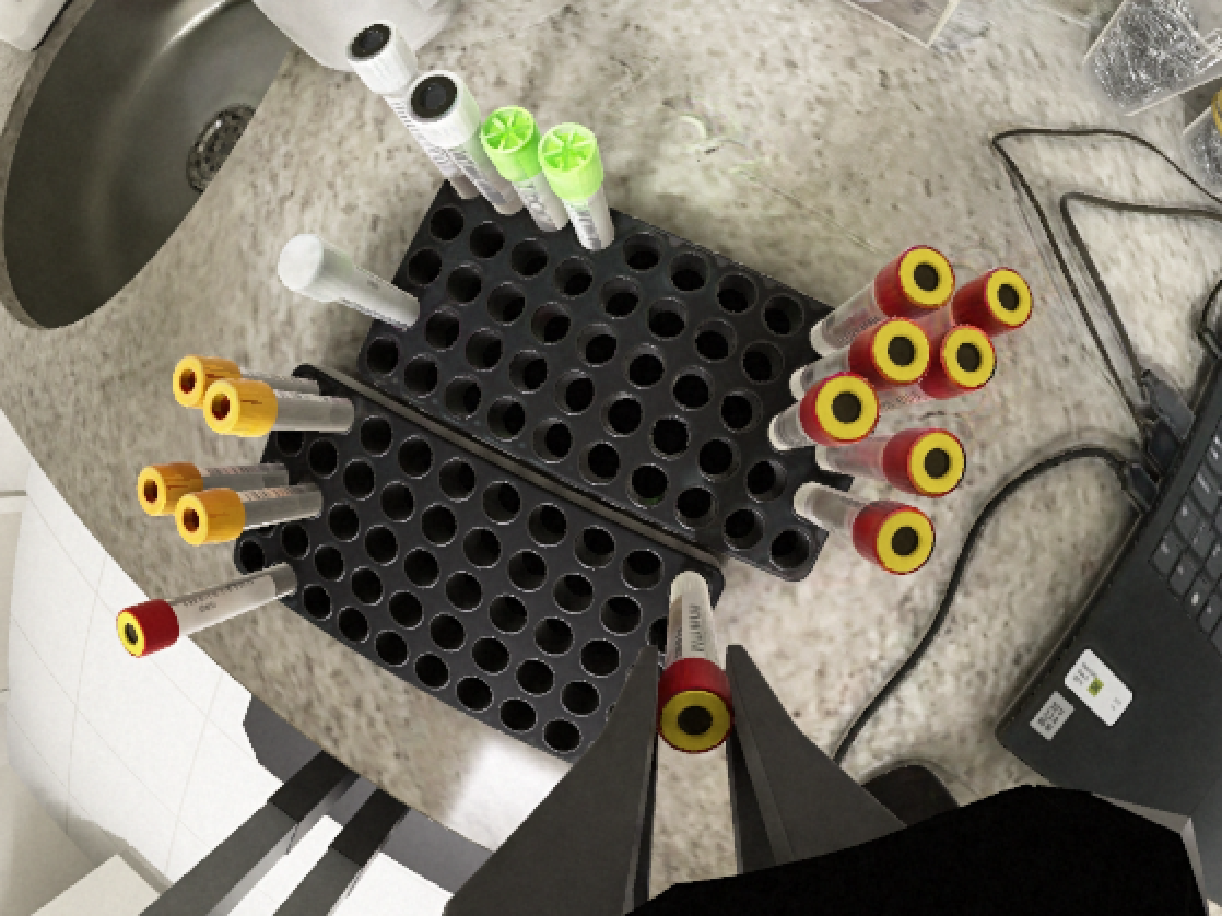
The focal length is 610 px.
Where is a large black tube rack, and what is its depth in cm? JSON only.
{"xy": [582, 337], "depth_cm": 21.2}
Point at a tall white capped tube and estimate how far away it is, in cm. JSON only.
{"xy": [429, 99], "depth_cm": 12.5}
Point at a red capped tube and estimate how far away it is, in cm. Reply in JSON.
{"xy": [147, 628], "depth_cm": 11.7}
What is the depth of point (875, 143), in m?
0.233
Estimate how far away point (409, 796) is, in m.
0.219
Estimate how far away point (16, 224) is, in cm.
27.1
